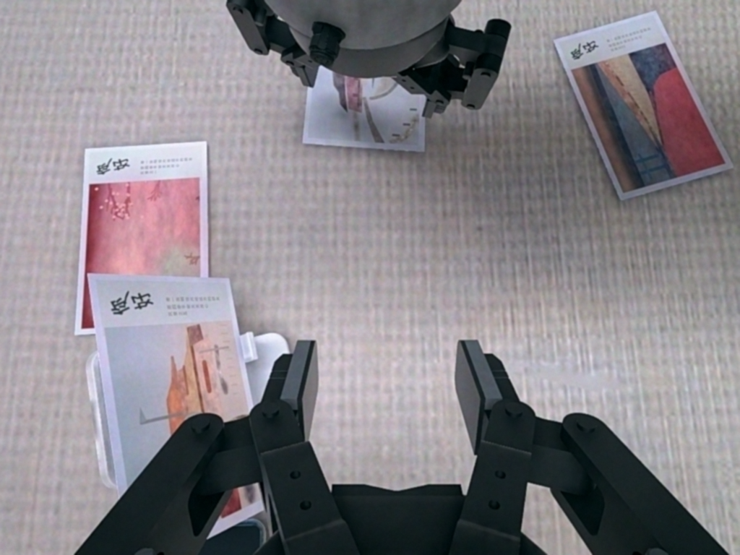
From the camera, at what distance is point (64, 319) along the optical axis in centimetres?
34.2

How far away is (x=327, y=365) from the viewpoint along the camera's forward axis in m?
0.337

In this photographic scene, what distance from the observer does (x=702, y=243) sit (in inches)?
14.07

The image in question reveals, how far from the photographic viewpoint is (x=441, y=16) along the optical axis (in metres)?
0.166

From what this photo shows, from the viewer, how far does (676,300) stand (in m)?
0.349

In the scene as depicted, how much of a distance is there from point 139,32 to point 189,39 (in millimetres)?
41

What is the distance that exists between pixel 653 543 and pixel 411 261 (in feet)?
0.854

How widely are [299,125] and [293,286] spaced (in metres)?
0.125

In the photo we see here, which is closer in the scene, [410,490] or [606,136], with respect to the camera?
[410,490]

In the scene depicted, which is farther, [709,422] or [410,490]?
[709,422]

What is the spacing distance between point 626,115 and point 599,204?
0.074m

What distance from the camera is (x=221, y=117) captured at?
373 millimetres

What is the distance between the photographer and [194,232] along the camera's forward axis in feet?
1.154

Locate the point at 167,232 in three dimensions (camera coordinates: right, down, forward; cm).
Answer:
(-14.6, -3.2, 35.2)

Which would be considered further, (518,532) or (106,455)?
(106,455)

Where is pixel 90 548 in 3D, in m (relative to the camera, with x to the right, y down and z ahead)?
(-0.057, 0.055, 0.100)

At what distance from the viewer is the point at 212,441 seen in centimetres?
12.8
